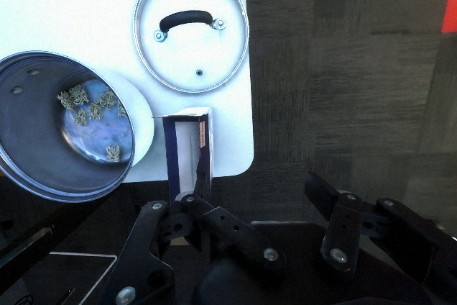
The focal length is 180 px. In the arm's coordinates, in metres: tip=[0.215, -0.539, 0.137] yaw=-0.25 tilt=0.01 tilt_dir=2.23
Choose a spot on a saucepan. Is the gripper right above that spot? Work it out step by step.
Saucepan: at (14, 131)
Going straight down, the gripper lands at: (238, 137)
Offset right in the picture: about -0.297 m
Offset up in the picture: about 0.028 m
Picture right, in the arm's axes = (cos(yaw), sin(yaw)) = (cos(-0.25), sin(-0.25)) = (0.969, -0.247)
Picture up, in the arm's axes = (-sin(yaw), cos(yaw)) = (0.247, 0.969)
Move = offset right * picture right + offset up * picture up = -0.297 * (0.969, -0.247) + 0.028 * (0.247, 0.969) = (-0.281, 0.100) m
Goal = tip + move = (0.215, -0.539) + (-0.281, 0.100) = (-0.066, -0.439) m
Length of the move = sqrt((-0.281)^2 + 0.100^2) = 0.298 m
Lined up (within 0.02 m)? 0.298 >= 0.02, so no
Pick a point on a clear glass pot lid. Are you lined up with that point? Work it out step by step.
Clear glass pot lid: at (189, 6)
Going straight down, the gripper lands at: (238, 137)
Offset right in the picture: about -0.072 m
Offset up in the picture: about 0.188 m
Picture right, in the arm's axes = (cos(yaw), sin(yaw)) = (cos(-0.25), sin(-0.25)) = (0.969, -0.247)
Picture up, in the arm's axes = (-sin(yaw), cos(yaw)) = (0.247, 0.969)
Move = offset right * picture right + offset up * picture up = -0.072 * (0.969, -0.247) + 0.188 * (0.247, 0.969) = (-0.023, 0.200) m
Goal = tip + move = (0.215, -0.539) + (-0.023, 0.200) = (0.192, -0.339) m
Length of the move = sqrt((-0.023)^2 + 0.200^2) = 0.201 m
Lined up (within 0.02 m)? 0.201 >= 0.02, so no
